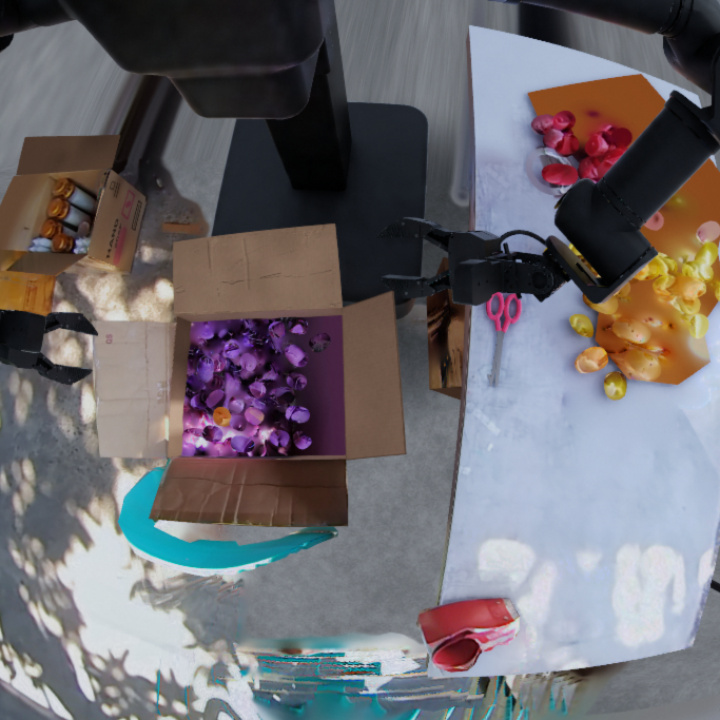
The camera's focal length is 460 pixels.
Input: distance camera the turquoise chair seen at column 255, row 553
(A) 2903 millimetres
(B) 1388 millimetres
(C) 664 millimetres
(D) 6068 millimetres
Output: C
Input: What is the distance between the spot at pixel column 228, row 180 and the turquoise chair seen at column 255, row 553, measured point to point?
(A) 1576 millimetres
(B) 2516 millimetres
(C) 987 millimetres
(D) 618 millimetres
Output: C
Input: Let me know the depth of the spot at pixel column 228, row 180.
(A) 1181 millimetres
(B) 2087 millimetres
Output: A
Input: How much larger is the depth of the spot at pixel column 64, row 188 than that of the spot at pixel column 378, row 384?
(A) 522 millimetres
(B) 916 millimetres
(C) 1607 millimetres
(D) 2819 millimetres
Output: A
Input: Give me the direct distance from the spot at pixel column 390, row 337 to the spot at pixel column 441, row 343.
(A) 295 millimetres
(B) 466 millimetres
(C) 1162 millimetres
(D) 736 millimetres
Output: B
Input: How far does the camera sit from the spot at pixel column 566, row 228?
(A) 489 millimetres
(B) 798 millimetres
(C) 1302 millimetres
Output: A
